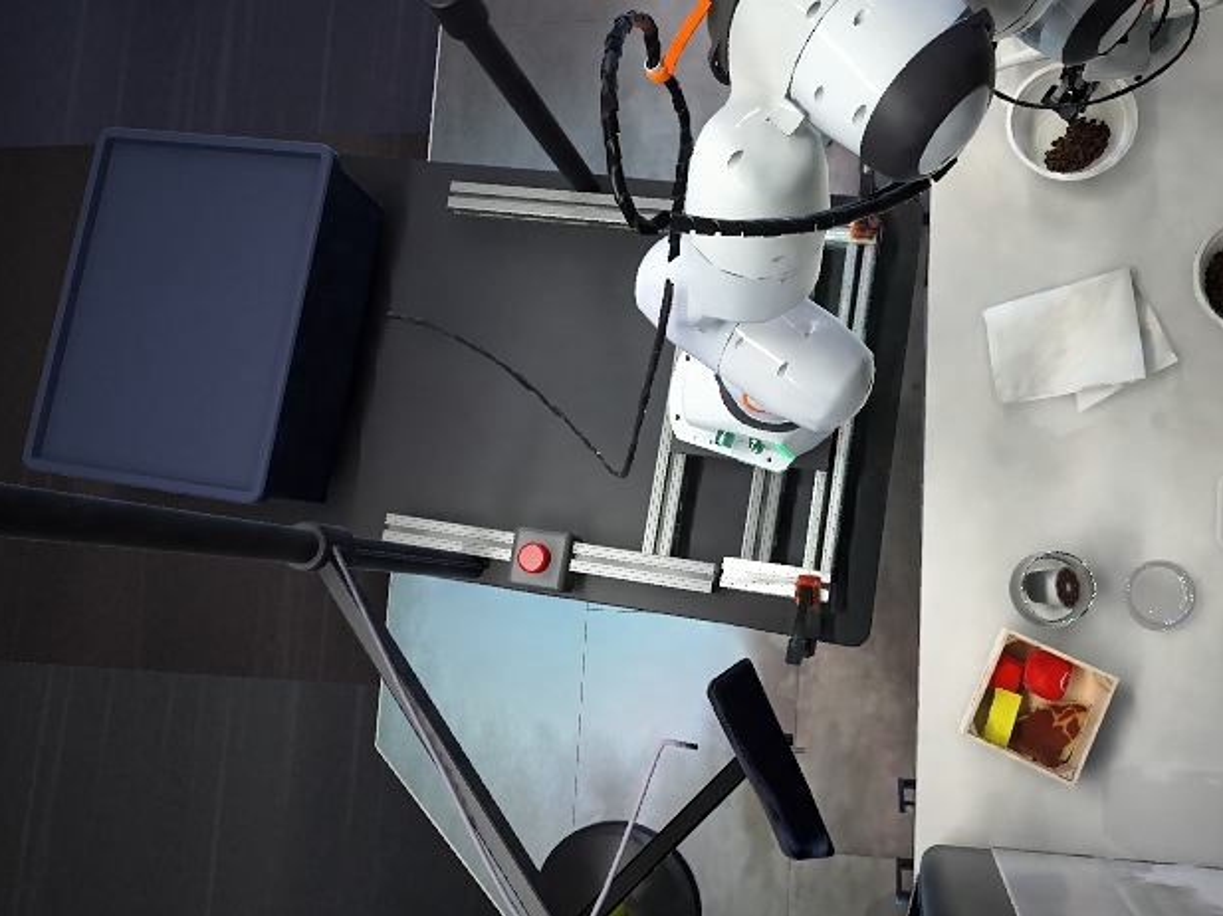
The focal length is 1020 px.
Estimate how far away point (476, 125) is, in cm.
241.0
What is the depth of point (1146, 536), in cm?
121.6
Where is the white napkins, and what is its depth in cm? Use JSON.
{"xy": [1081, 326], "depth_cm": 124.7}
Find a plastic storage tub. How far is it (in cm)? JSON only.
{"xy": [217, 256], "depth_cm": 135.0}
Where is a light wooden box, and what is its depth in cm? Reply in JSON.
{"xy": [1105, 685], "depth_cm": 114.3}
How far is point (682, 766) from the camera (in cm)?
212.4
